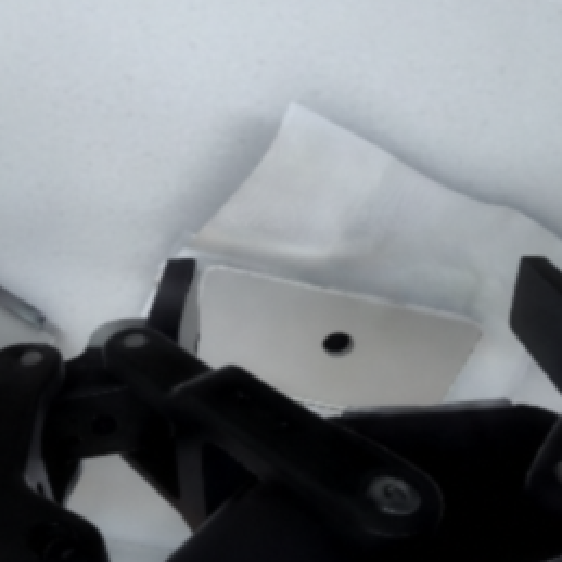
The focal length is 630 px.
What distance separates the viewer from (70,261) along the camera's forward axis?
40.1 centimetres

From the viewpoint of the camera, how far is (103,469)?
0.551 meters

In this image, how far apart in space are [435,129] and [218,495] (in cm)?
27.9

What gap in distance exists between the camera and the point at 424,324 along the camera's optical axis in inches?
14.71

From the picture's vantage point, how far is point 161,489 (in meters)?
0.107

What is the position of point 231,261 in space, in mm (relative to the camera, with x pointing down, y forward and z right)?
(-11, 368, -29)

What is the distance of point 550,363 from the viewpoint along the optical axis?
0.460 feet

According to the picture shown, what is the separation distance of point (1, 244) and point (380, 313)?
25.3cm

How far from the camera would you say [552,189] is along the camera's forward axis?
13.80 inches

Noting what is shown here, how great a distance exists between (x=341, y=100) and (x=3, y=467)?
0.285 m

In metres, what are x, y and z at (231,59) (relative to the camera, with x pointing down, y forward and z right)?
(-0.116, 0.313, -0.026)

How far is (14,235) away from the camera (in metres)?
0.390

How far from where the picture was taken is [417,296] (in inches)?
15.29

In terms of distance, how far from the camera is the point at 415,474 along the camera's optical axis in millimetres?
74

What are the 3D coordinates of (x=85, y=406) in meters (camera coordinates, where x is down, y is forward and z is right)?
(0.022, 0.105, -0.034)

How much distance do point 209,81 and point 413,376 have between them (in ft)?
0.735
